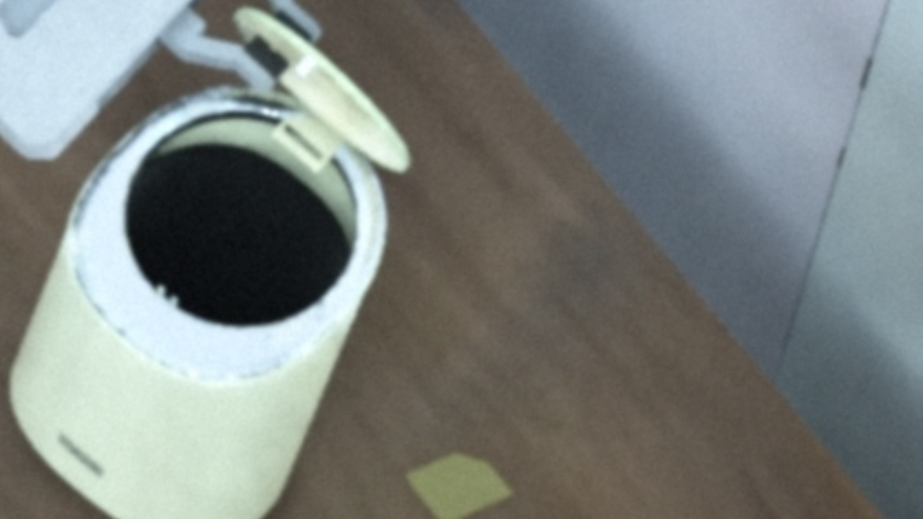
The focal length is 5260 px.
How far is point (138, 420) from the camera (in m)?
2.172
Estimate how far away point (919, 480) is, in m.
2.444
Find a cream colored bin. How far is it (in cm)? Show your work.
Position in the image: (230, 261)
Endpoints: (70, 217), (346, 334)
Span in pixels = √((346 − 70)² + (334 − 217)²) = 300 px
Real span ≈ 12.3 cm
Depth = focal length × real span ÷ span in pixels = 5260 × 12.3 ÷ 300 = 215.7 cm
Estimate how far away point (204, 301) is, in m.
2.271
